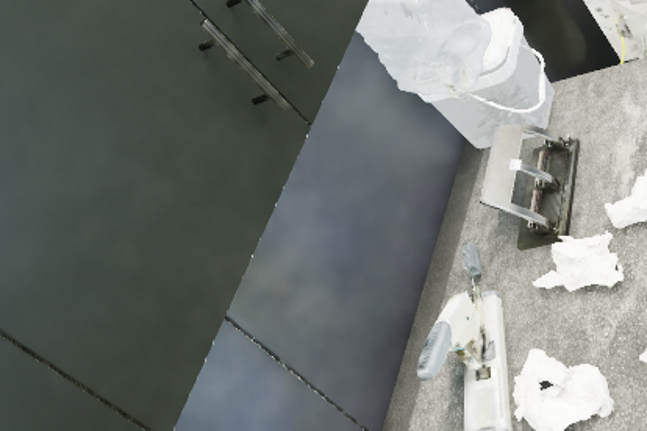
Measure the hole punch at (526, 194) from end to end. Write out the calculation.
Real size ≈ 26.5 cm
Edges: (520, 250), (535, 126)
Size in pixels = √((535 − 520)² + (250 − 126)²) = 125 px
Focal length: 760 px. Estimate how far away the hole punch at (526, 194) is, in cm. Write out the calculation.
Distance = focal length × real size / size in pixels = 760 × 26.5 / 125 = 161.1 cm
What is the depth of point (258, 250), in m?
1.321
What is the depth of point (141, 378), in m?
0.753
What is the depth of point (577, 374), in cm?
123.2
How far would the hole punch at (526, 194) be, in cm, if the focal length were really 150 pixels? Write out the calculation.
Distance = focal length × real size / size in pixels = 150 × 26.5 / 125 = 31.8 cm
